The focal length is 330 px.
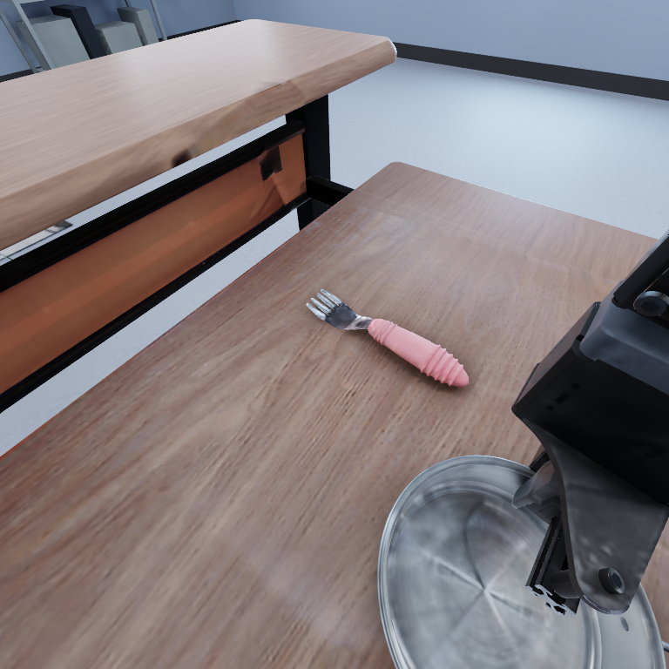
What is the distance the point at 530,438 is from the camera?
20.1 cm

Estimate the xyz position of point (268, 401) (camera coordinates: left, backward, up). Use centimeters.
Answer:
(4.4, -22.0, -4.5)

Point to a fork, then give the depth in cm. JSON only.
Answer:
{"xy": [380, 331], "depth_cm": 23.5}

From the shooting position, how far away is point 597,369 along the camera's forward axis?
0.085 metres

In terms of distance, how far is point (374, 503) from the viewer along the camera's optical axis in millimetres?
180

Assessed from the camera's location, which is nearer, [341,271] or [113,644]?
[113,644]

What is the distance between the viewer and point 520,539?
0.155 meters

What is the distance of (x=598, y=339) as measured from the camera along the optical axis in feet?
0.268

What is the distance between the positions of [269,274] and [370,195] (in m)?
0.167

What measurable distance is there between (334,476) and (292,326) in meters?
0.119

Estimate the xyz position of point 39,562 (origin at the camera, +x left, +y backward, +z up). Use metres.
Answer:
(0.151, -0.167, -0.117)

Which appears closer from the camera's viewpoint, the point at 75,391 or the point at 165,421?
the point at 165,421

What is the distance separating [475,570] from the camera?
14.8cm

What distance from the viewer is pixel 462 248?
12.39 inches

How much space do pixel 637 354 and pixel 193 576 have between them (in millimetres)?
202

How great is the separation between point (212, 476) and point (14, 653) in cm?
10.5

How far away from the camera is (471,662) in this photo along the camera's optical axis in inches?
5.11
